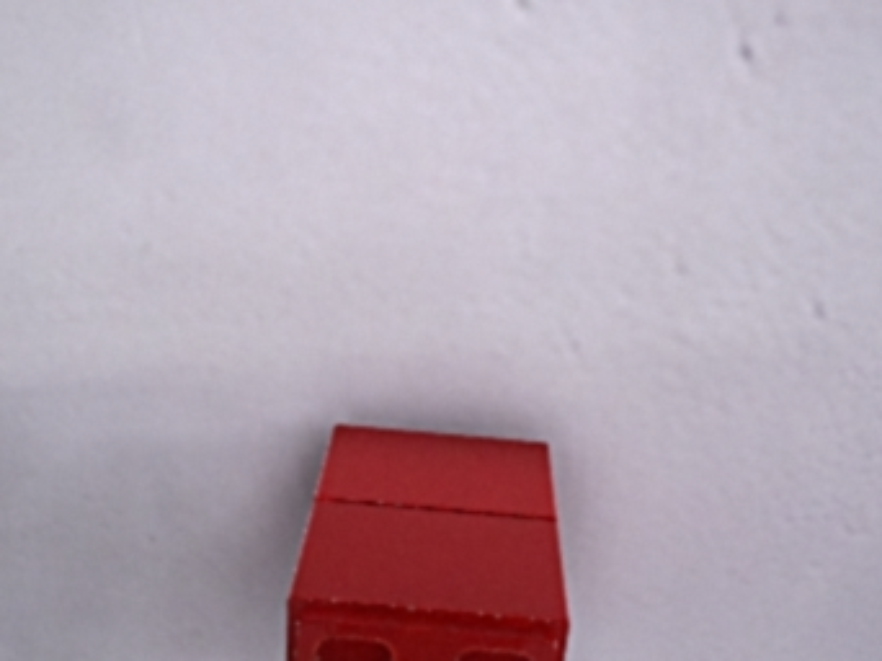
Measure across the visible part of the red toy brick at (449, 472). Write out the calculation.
True span: about 3.1 cm
Endpoints: (325, 461), (554, 482)
Apparent span = sqrt((554 - 325)^2 + (482 - 461)^2) = 230 px
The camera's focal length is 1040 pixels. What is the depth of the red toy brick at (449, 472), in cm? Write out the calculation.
Depth = focal length * true span / apparent span = 1040 * 3.1 / 230 = 14.0 cm
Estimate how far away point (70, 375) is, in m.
0.149
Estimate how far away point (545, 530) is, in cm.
12.8
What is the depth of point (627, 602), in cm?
16.0
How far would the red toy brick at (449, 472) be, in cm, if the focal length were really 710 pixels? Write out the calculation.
Depth = focal length * true span / apparent span = 710 * 3.1 / 230 = 9.6 cm
